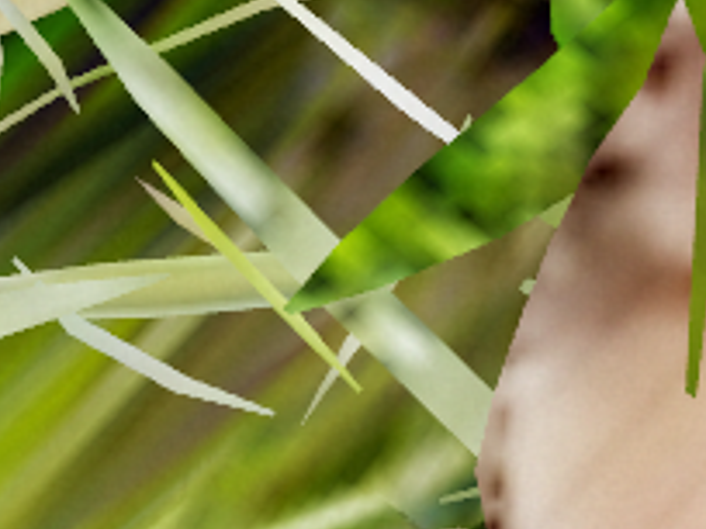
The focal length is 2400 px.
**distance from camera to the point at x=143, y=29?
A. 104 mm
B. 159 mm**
B

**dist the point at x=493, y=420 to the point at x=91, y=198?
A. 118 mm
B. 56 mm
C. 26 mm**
B

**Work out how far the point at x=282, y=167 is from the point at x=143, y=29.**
16 mm.

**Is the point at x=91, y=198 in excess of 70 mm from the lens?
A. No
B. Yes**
B

